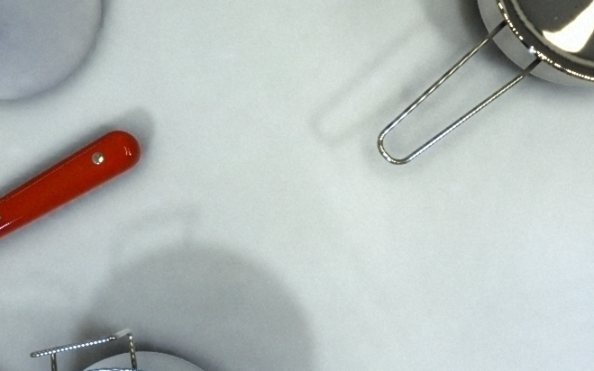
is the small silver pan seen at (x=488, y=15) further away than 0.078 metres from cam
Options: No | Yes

Yes

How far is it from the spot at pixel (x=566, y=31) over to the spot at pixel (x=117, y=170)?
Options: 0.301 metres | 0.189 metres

0.189 metres

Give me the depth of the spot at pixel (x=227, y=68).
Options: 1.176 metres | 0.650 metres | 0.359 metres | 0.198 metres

0.198 metres

